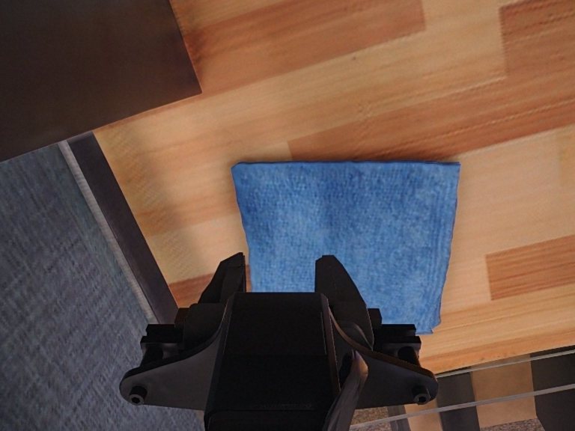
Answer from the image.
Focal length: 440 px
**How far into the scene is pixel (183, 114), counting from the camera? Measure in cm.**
20.8

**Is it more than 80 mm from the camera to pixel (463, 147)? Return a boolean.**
True

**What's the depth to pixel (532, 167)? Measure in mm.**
212

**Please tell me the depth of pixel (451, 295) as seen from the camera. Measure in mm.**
243

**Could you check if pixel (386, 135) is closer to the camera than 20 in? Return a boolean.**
True

